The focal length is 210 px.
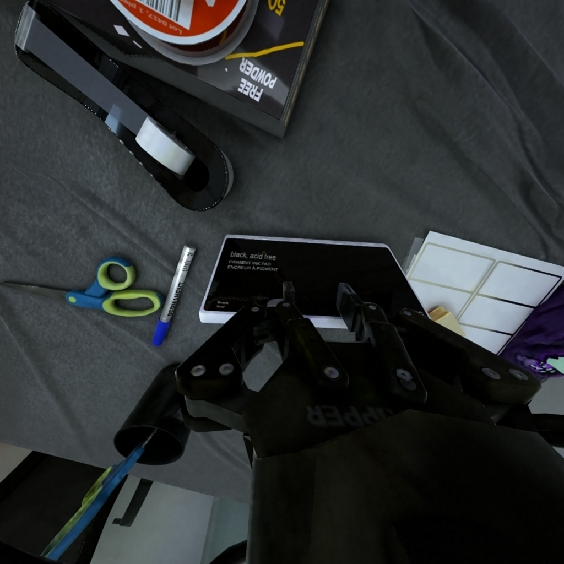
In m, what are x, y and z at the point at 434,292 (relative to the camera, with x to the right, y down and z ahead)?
(0.215, 0.015, 0.288)

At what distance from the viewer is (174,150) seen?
0.163 meters

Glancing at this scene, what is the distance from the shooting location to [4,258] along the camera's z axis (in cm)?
25.9

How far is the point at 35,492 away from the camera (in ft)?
2.510

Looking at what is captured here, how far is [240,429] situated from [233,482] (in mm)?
601

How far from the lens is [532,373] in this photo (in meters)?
0.302

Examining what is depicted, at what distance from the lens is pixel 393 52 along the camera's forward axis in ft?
0.625

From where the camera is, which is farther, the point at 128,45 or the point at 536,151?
the point at 536,151

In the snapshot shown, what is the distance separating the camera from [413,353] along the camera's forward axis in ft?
0.398

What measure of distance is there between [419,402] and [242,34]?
23.5cm

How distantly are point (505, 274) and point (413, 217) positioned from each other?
161 millimetres

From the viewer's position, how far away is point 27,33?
135mm

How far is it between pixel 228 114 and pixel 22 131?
0.693ft

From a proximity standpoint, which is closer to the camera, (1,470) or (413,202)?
(413,202)

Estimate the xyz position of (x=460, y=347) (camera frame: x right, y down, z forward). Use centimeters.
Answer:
(8.1, 3.0, 9.3)

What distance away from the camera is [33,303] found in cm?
28.8

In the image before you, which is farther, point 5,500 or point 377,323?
point 5,500
